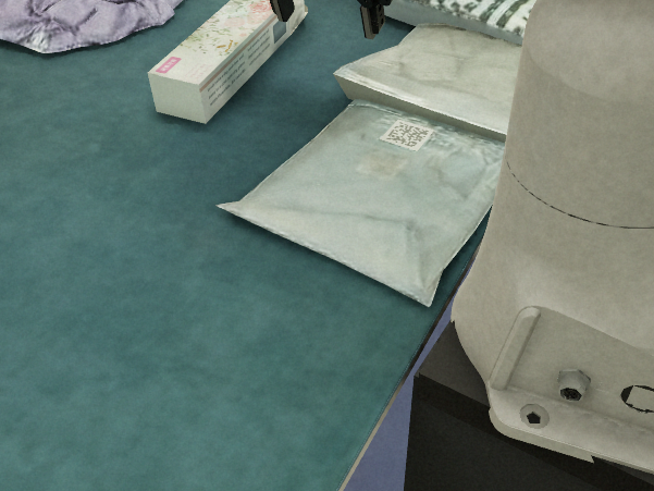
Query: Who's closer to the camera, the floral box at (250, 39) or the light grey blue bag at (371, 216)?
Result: The light grey blue bag.
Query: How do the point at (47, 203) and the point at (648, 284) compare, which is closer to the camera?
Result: The point at (648, 284).
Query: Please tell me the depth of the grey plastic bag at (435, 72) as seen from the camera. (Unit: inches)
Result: 28 inches.
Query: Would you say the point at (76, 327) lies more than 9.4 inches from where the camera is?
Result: Yes.
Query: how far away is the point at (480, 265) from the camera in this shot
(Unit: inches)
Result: 17 inches.
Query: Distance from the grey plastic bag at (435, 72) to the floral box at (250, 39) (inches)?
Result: 7 inches.
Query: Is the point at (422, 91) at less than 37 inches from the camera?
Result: Yes.
